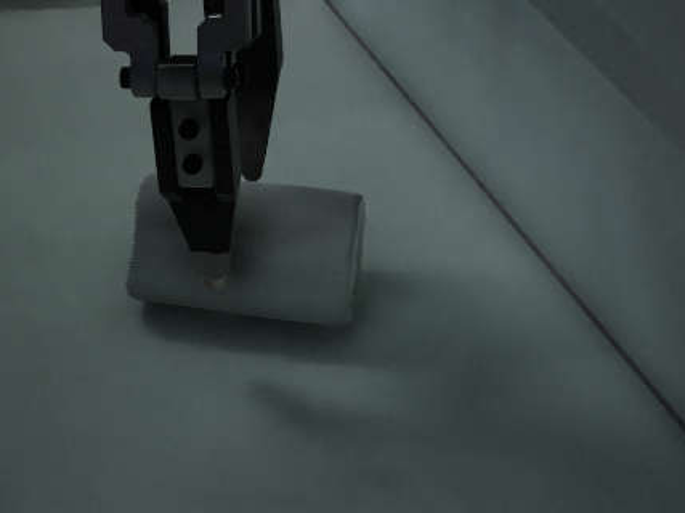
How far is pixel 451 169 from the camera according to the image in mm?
708

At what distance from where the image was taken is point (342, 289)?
1.961 feet

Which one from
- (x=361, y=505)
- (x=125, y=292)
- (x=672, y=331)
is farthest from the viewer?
(x=125, y=292)

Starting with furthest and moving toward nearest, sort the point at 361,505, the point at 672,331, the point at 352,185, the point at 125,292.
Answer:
the point at 352,185 > the point at 125,292 > the point at 672,331 > the point at 361,505

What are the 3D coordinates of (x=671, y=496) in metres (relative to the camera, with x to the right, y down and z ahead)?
(0.085, 0.062, 0.558)

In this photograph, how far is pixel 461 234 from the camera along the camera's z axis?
26.39 inches

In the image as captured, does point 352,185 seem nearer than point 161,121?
No

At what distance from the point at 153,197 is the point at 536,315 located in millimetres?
118

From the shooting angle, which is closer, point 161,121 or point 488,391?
point 161,121

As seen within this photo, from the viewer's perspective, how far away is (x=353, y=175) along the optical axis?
700 mm

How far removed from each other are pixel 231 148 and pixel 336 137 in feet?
0.56

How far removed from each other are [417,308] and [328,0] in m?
0.22

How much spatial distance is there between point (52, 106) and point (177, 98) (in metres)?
0.20

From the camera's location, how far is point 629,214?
60.2 centimetres

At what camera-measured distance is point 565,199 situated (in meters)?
0.64

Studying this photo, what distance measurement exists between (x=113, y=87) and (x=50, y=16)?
0.205ft

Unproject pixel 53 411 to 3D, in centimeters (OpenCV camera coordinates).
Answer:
(-7.7, 4.1, 57.3)

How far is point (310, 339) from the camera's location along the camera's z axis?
0.61 meters

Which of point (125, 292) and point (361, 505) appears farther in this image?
point (125, 292)

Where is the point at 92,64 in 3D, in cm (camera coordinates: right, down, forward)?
(-8.8, -6.7, 75.9)

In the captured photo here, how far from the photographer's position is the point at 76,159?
2.286 ft

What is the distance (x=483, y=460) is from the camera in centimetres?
56.6

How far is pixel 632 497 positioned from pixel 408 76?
23.6cm
